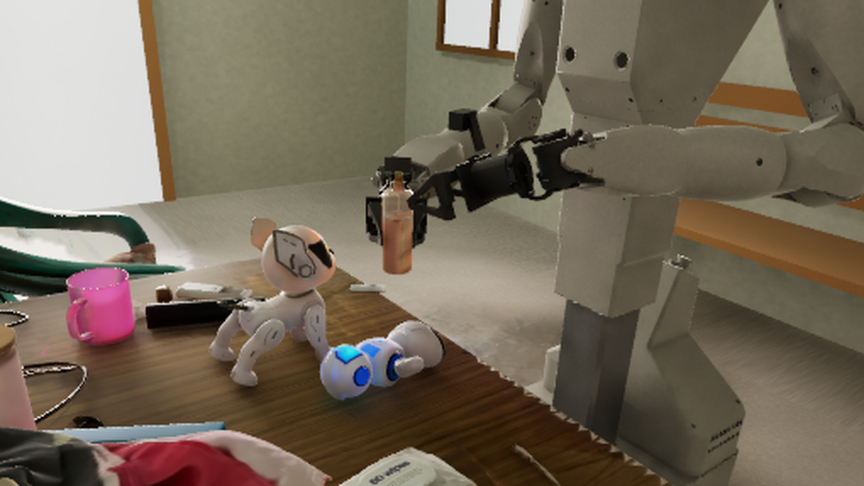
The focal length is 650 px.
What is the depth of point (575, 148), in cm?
80.8
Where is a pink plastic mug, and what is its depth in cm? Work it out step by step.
Location: (100, 314)
Opposite edges: (94, 269), (103, 345)
Span in the image = √((103 - 94)² + (345 - 269)²) = 77 px
True span ≈ 12.2 cm
Distance from the camera = focal length · true span / span in the image = 650 · 12.2 / 77 = 103.0 cm
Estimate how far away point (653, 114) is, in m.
1.158
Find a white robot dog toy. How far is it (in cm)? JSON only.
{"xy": [297, 302], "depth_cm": 91.4}
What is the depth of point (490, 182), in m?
0.883
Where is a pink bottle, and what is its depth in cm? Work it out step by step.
Location: (398, 256)
Opposite edges: (398, 183), (398, 274)
Span in the image = 274 - 183 = 91 px
True span ≈ 14.2 cm
Distance from the camera = focal length · true span / span in the image = 650 · 14.2 / 91 = 101.4 cm
